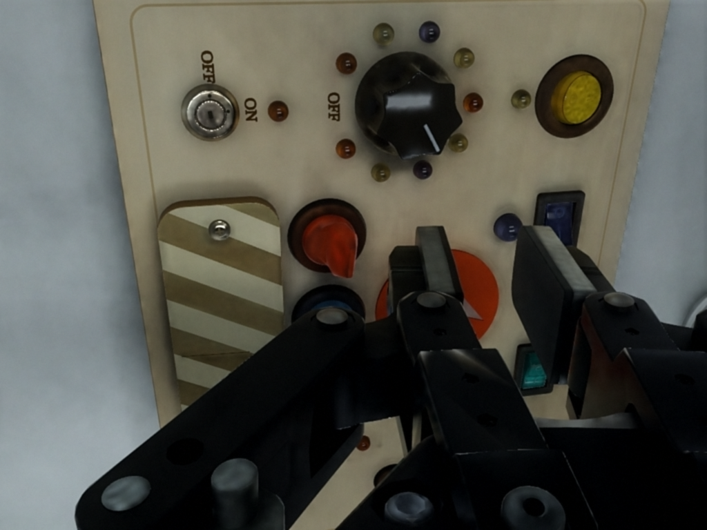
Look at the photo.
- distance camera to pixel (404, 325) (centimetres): 12
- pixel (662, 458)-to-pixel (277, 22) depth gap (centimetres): 8
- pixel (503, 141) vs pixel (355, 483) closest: pixel (503, 141)
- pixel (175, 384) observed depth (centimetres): 21
